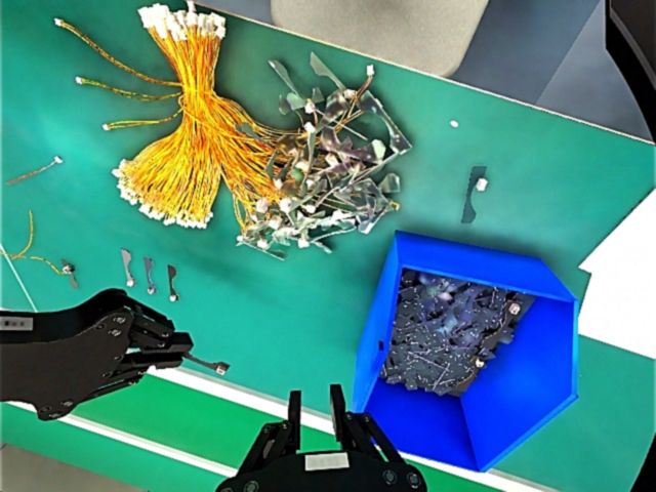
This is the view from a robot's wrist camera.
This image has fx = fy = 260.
Report the depth value at the flat dark gray strip seen at [468, 210]. Give it in centimeters.
Answer:
20.8
Which is at a greater distance from the camera, the blue bin seen at [422, 371] or the point at [546, 407]?
Answer:
blue bin seen at [422, 371]
What is the Euclidean distance between the flat gray-brown strip seen at [214, 366] and the flat dark gray strip seen at [468, 210]? Give it in centimeters.
Answer:
26.0
How far back from the lens is the point at [648, 98]? Give it in centimeters.
Answer:
1.1
